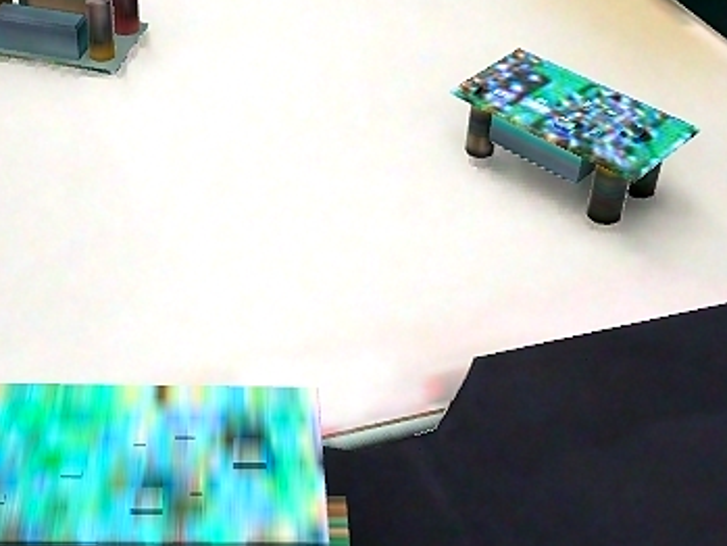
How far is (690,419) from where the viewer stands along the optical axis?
286mm

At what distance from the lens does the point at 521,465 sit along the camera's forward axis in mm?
271

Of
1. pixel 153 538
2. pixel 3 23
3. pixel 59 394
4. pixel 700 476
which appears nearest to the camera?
pixel 153 538

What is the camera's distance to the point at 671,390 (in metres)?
0.292

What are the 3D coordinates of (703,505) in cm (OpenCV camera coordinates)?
(6.7, 4.6, 26.7)

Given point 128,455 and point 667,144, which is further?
point 667,144

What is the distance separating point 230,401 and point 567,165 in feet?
0.601

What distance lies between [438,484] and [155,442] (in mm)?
80

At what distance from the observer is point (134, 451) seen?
0.660 ft

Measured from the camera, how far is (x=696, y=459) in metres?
0.277

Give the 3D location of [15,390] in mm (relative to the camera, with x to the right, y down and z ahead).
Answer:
(-56, 19, 209)

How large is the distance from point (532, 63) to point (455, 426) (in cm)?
15.3

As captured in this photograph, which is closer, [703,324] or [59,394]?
[59,394]

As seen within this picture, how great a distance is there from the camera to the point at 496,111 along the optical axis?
1.230ft

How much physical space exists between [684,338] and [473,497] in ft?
0.238

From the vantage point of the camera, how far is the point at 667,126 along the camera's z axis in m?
0.374

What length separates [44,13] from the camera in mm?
422
